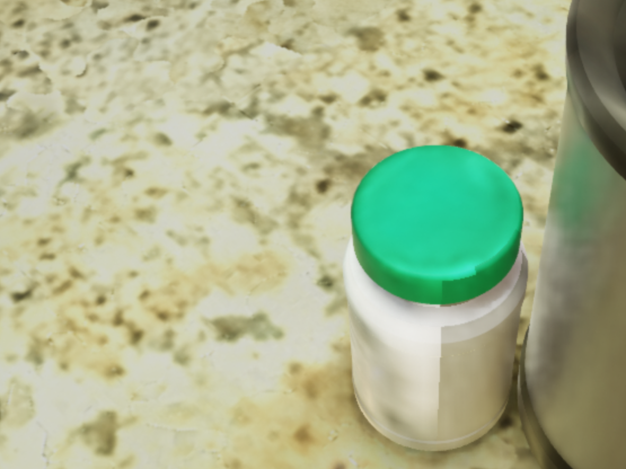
- At what distance from the camera does the spot at (596, 236) appear?
- 223 mm
- What depth would a depth sensor at the camera report for the spot at (396, 284)?
- 256 mm
- What's the range from the camera to the spot at (128, 245)?
- 367 mm
- Of the spot at (394, 368) and the spot at (305, 196), which lies nearer to the camera?
- the spot at (394, 368)
